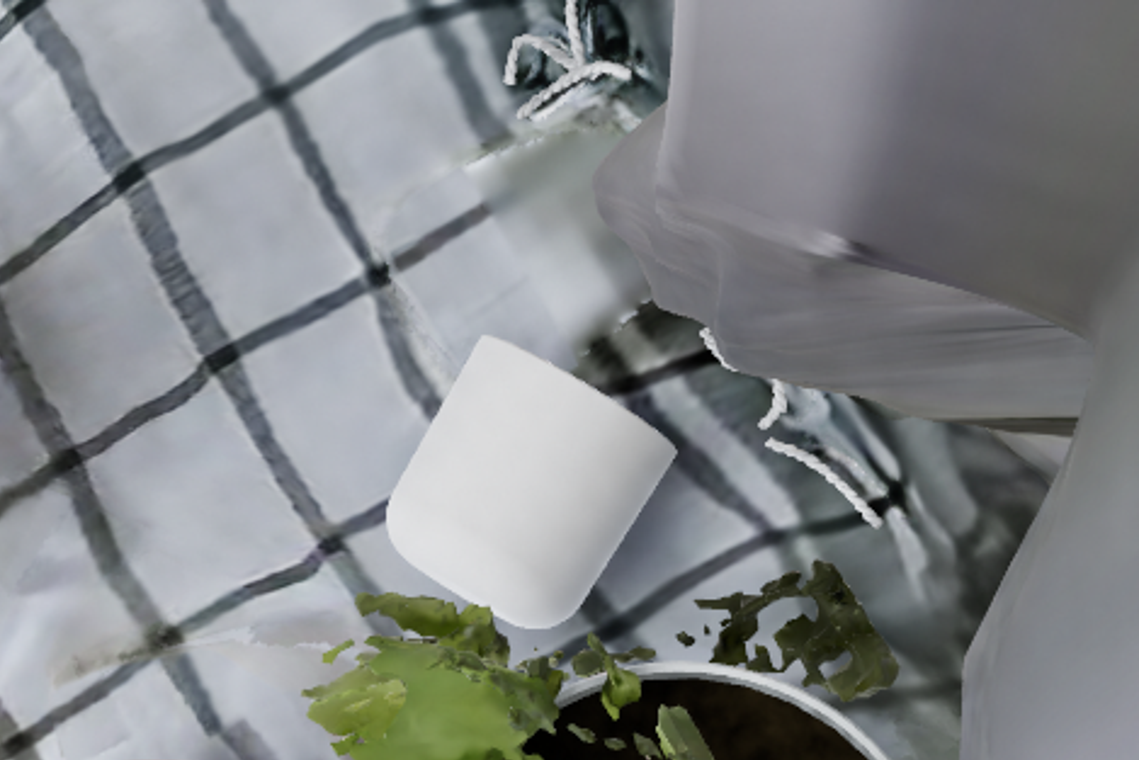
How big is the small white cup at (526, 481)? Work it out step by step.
True span ≈ 7.2 cm
Opposite edges: (459, 594), (585, 384)
Span in pixels = √((585 - 459)² + (594 - 384)²) = 245 px
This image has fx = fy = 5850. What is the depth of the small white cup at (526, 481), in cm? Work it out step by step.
Depth = focal length · true span / span in pixels = 5850 · 7.2 / 245 = 171.9 cm
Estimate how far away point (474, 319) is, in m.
1.75
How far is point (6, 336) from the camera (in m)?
1.76
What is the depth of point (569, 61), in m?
1.74
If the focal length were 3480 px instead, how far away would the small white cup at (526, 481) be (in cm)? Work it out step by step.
Depth = focal length · true span / span in pixels = 3480 · 7.2 / 245 = 102.3 cm
